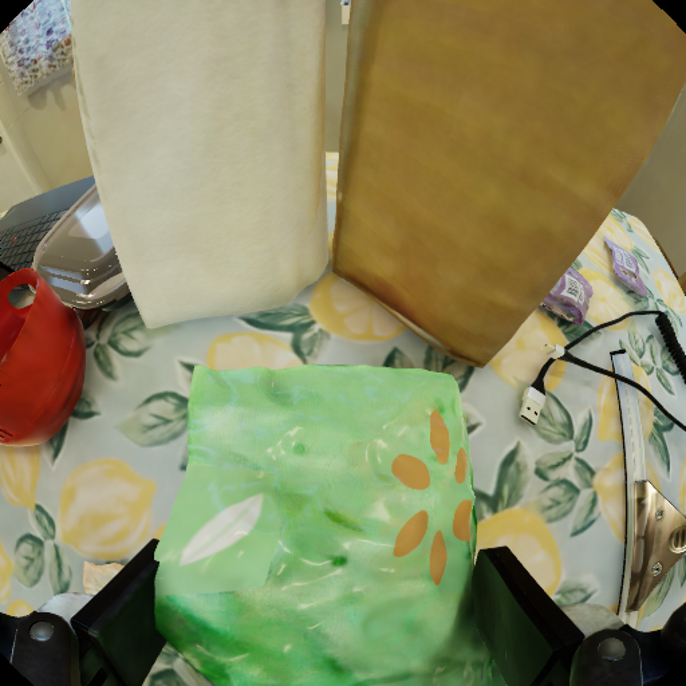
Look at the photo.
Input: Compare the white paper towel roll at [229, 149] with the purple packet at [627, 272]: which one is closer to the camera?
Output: It's the white paper towel roll.
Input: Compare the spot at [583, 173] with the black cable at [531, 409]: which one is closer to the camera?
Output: It's the spot at [583, 173].
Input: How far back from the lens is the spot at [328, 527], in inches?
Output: 2.5 in.
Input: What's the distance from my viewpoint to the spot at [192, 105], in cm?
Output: About 7.9 cm.
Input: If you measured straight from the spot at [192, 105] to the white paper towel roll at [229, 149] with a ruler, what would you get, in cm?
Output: That's roughly 2.5 cm.
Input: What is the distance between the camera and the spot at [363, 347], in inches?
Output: Somewhere near 7.6 in.
